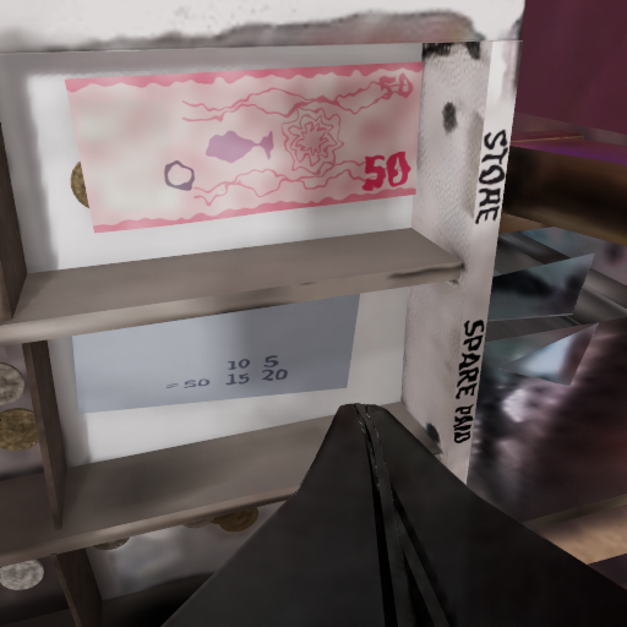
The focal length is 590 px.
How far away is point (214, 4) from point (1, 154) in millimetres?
109

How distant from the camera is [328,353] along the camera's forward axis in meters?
0.336

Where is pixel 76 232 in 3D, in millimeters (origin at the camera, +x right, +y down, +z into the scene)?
(-108, -37, 270)

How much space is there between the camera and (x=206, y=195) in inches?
10.73

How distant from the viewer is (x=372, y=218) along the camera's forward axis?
31.2cm

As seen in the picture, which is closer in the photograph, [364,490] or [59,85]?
[364,490]

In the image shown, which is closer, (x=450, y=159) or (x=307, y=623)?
(x=307, y=623)

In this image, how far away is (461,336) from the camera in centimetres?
28.6

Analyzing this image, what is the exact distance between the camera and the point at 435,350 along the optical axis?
31.5 cm

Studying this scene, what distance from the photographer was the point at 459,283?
28.0 centimetres

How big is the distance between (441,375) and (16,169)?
0.731 feet

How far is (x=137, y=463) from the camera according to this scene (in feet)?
1.056

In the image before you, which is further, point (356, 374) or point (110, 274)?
point (356, 374)

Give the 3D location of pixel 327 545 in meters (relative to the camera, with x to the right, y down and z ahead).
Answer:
(0.001, 0.018, 0.045)

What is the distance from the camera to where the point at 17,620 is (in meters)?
0.353

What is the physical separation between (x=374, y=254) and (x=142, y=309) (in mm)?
112

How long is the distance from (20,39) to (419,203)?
0.633 ft
